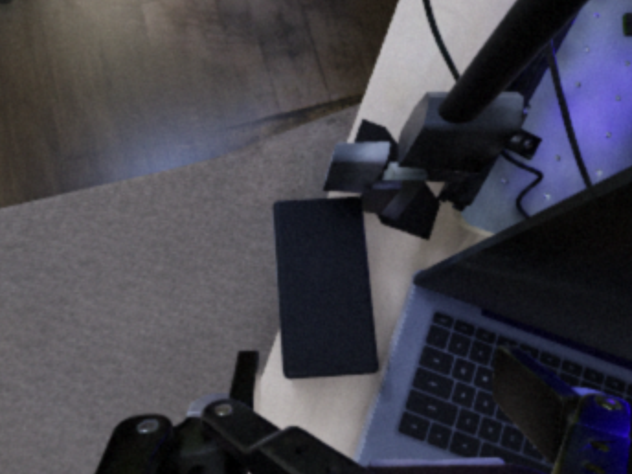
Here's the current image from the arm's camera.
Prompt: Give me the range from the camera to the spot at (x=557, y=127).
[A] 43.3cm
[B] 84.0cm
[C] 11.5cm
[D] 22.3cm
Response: A

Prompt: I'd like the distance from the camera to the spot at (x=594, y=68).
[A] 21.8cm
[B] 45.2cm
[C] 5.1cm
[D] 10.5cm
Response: B

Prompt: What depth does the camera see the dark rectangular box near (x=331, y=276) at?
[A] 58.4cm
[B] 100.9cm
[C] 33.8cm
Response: C

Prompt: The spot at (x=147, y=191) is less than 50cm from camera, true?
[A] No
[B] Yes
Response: A

